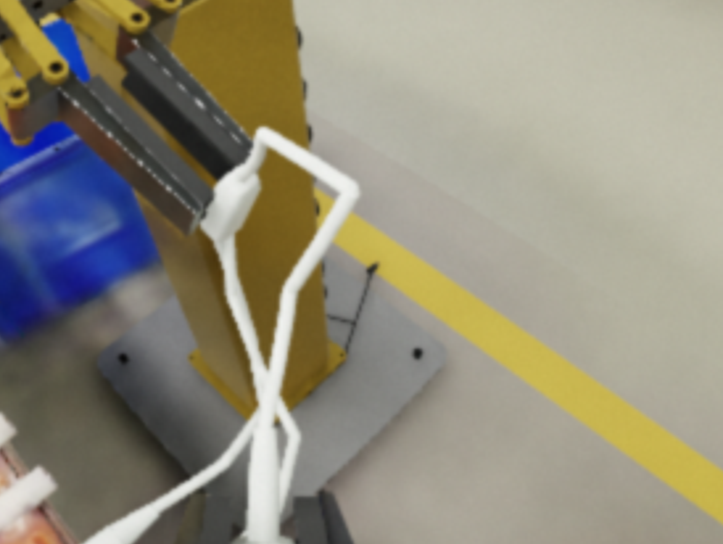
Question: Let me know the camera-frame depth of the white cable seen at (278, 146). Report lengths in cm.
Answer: roughly 17.9 cm

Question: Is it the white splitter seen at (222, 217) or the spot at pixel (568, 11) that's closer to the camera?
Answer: the white splitter seen at (222, 217)

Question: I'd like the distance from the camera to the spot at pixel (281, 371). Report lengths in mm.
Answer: roughly 186 mm

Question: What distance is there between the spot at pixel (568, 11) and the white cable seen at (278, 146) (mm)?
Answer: roughly 1824 mm

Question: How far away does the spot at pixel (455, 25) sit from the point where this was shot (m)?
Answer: roughly 1.701 m

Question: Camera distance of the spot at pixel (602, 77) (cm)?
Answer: roughly 156.1 cm

